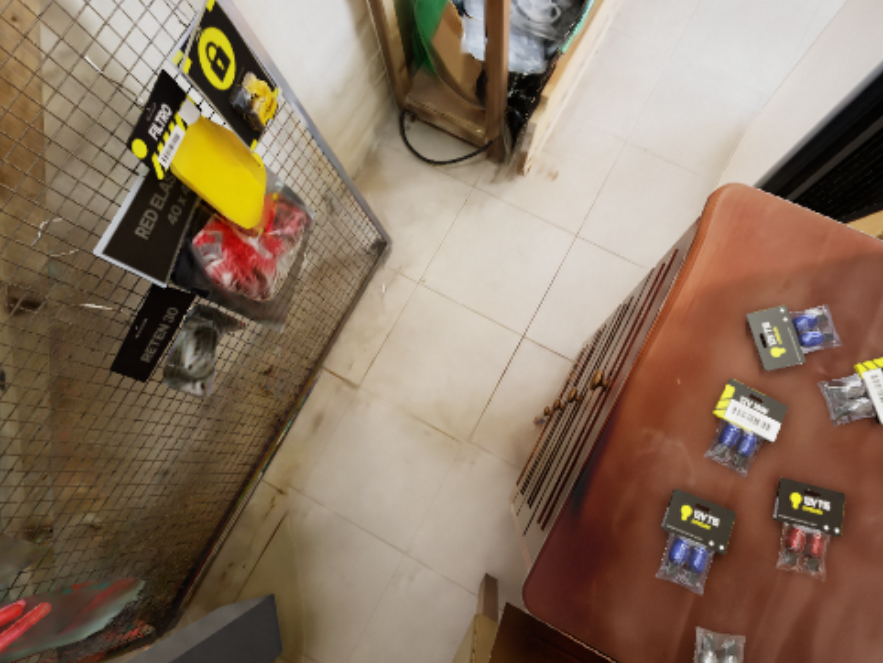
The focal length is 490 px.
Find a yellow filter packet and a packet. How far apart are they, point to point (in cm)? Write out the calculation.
Yellow filter packet: at (193, 136), depth ≈ 69.5 cm
Packet: at (797, 539), depth ≈ 43.3 cm
Gap across the image ≈ 83.1 cm
Depth gap = 69.5 - 43.3 = 26.2 cm
Straight-line distance = √(gap across the image² + depth gap²) = √(83.1² + 26.2²) = 87.1 cm
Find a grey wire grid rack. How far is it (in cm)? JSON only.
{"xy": [165, 618], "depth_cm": 119.7}
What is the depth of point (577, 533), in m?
0.456
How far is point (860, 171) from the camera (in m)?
0.774
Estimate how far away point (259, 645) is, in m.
1.136
